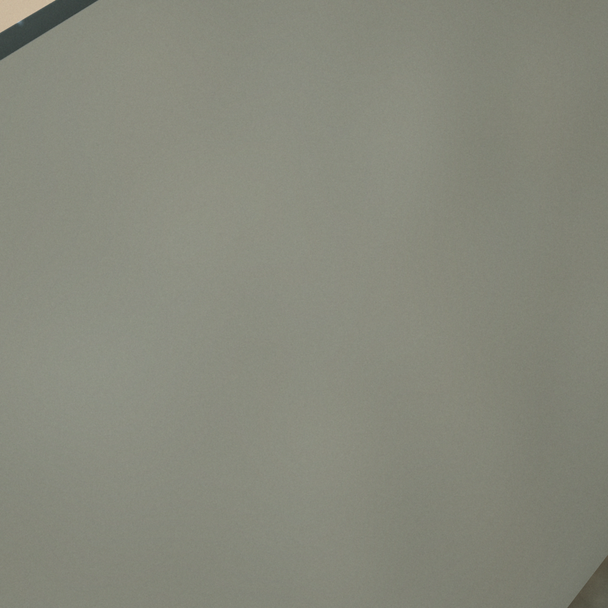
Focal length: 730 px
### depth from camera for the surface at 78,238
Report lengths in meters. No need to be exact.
0.63 m

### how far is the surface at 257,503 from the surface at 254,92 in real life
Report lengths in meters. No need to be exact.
0.43 m

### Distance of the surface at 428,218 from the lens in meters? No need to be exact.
0.85 m

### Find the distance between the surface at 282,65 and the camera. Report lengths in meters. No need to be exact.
0.71 m

